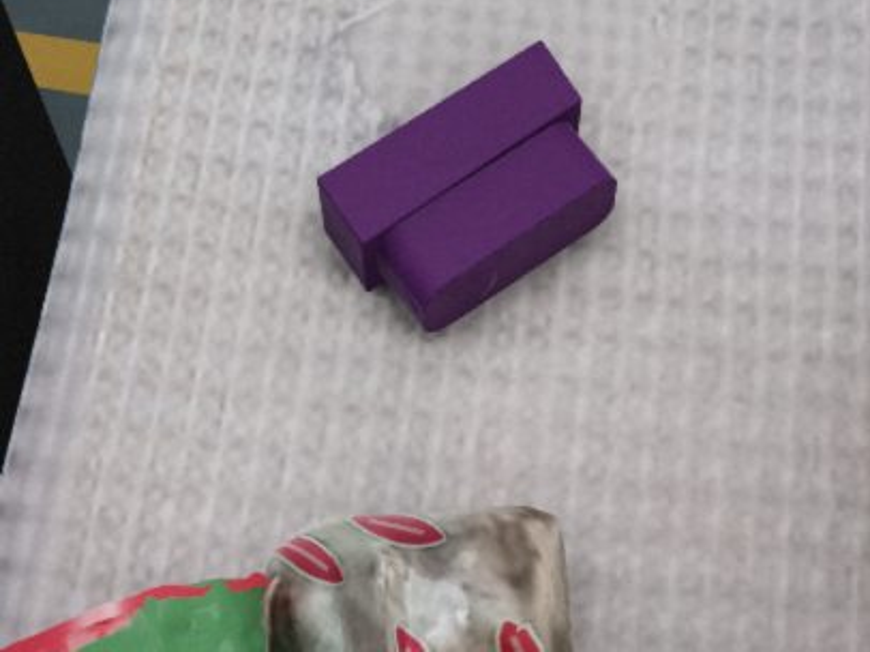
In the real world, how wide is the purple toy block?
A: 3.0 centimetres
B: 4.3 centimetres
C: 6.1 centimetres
C
